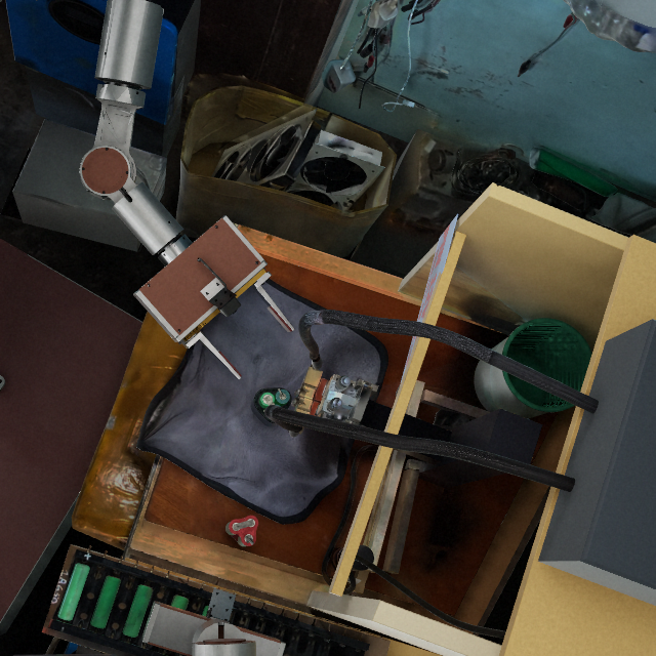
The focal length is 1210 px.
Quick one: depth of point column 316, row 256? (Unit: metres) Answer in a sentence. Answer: The distance between the camera and point column 316, row 256 comes out to 1.68m.
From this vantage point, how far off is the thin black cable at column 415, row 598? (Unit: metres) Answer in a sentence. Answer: Along the camera's viewing axis, the thin black cable at column 415, row 598 is 1.34m out.
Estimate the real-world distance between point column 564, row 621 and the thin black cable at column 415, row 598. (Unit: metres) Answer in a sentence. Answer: The 3D distance between point column 564, row 621 and the thin black cable at column 415, row 598 comes to 0.21m.
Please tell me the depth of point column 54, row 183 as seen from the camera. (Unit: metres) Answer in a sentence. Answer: Point column 54, row 183 appears at a camera distance of 1.97m.
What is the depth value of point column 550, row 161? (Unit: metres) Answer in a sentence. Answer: From the viewpoint of this photo, point column 550, row 161 is 2.32m away.
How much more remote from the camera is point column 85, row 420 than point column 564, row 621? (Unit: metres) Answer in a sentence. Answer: The range offset of point column 85, row 420 beyond point column 564, row 621 is 0.85m.
